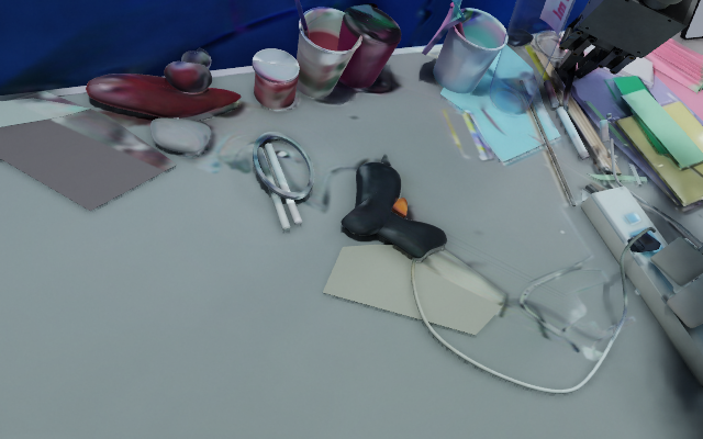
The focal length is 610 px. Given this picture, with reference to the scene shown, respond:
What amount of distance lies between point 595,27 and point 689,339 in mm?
374

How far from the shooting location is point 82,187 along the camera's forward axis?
1.921 ft

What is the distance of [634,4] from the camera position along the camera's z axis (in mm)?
670

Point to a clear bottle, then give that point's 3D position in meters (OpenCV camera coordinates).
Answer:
(519, 54), at (0.198, -0.195, 0.726)

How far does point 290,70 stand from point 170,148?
0.157 m

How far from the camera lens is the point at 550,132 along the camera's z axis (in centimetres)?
80.5

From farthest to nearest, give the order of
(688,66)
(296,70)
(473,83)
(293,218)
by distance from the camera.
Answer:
(688,66), (473,83), (296,70), (293,218)

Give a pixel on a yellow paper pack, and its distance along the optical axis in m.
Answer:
(687,181), 0.808 m

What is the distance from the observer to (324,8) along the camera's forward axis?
69.6 cm

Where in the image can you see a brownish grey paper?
[62, 147]

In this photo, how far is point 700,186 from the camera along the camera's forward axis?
81.0 cm

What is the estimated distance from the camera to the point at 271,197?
2.074 feet

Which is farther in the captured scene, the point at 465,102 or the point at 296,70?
the point at 465,102

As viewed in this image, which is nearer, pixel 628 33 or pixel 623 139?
pixel 628 33

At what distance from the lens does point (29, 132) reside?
60.3 centimetres

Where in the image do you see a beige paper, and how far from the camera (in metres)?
(447, 289), 0.629 metres

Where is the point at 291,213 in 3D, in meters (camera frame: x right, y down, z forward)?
(-0.061, -0.006, 0.626)

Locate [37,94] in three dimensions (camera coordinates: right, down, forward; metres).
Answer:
(-0.321, -0.128, 0.630)

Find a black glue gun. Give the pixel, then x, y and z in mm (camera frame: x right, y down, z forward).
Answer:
(417, 238), at (69, 20, 635)

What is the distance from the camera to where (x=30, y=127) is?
60.6cm

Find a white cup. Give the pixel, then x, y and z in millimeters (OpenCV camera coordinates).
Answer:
[321, 27], at (-35, -223, 714)

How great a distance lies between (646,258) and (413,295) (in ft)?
0.924

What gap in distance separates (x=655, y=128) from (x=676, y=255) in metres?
0.261
